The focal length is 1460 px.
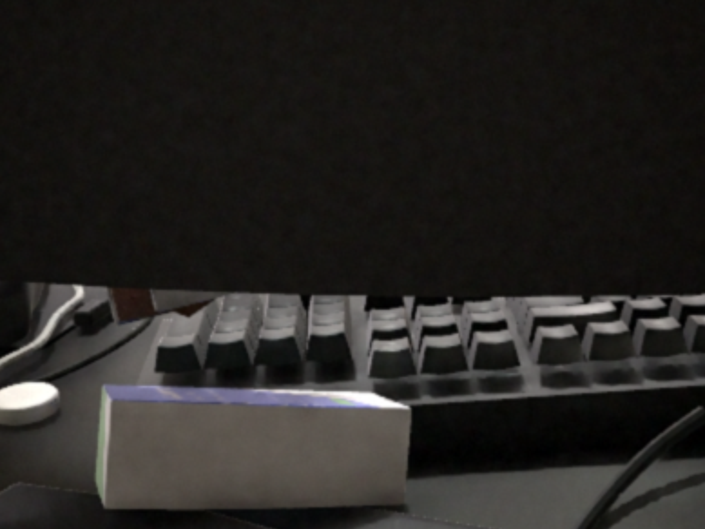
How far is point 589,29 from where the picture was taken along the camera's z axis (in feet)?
0.981

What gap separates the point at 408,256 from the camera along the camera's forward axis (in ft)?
1.071

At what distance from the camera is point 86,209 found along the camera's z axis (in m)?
0.343

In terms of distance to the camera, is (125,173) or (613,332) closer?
(125,173)

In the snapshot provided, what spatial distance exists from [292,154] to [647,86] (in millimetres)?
78

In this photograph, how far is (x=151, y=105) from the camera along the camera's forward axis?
1.074 ft

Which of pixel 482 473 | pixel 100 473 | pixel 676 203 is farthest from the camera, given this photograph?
pixel 482 473

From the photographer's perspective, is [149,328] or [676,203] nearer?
[676,203]

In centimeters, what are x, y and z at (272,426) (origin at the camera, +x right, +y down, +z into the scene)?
(-2.5, 5.0, 45.5)

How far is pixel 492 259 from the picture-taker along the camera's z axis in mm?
323

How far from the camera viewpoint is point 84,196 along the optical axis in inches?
13.47

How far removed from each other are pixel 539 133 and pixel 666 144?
27 mm

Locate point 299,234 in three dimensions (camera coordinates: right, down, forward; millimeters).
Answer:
(-12, -7, 330)

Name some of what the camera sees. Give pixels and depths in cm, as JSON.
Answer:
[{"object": "white round puck", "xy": [42, 399], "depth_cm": 58.8}, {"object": "small box", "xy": [301, 446], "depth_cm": 45.8}]

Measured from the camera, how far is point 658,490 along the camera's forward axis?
1.634ft

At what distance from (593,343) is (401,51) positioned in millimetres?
246

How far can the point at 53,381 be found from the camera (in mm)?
625

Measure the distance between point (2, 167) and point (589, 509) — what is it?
0.751ft
